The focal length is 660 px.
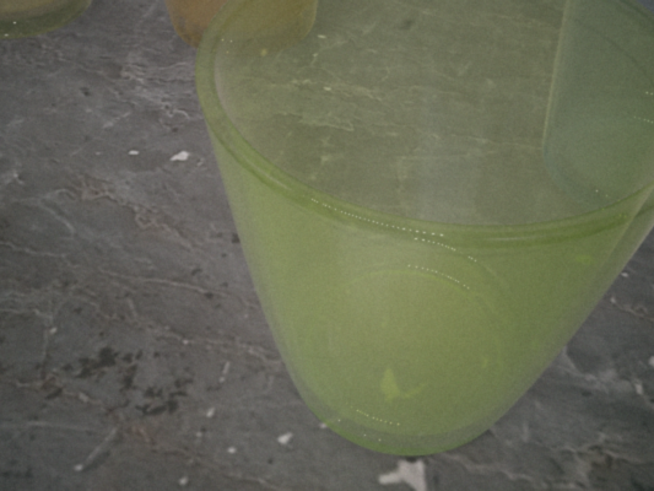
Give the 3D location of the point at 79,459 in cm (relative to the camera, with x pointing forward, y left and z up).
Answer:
(16.0, 5.9, -5.1)

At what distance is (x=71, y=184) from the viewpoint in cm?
22.3

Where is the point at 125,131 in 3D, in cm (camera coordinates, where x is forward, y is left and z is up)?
(24.1, 7.2, 4.1)

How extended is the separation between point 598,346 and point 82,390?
0.138 metres

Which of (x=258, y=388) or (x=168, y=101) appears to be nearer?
(x=258, y=388)

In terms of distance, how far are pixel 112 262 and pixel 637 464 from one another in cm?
15.3

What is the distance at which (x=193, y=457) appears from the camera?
16.0cm

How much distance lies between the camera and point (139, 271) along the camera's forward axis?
198 millimetres

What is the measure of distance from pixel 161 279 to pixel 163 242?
1.5 centimetres

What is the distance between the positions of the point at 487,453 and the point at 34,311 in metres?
0.128

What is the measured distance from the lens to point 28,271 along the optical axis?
0.198m

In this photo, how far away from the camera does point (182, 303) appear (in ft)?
0.625

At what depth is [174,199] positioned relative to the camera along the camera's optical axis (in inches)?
8.61

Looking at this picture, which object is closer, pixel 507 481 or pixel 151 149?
pixel 507 481

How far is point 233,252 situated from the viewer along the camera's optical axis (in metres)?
0.204

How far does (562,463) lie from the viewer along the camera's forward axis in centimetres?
15.9

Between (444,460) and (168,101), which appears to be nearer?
(444,460)
